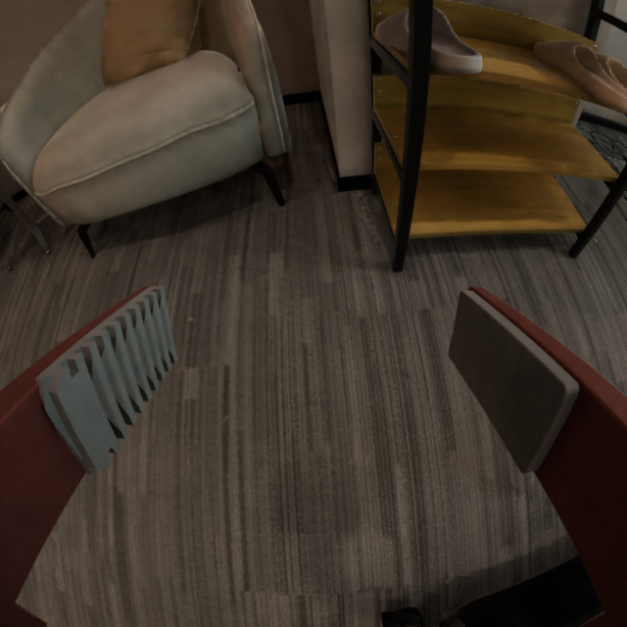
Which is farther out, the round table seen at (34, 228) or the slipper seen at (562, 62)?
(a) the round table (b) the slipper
a
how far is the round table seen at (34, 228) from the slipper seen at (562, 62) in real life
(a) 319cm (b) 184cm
b
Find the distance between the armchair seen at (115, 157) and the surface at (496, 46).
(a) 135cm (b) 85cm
b
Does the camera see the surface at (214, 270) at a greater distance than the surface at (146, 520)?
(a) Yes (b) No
a
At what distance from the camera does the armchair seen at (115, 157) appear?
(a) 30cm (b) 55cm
b
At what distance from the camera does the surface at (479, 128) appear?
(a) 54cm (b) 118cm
a
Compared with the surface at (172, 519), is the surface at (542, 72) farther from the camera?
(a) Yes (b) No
b
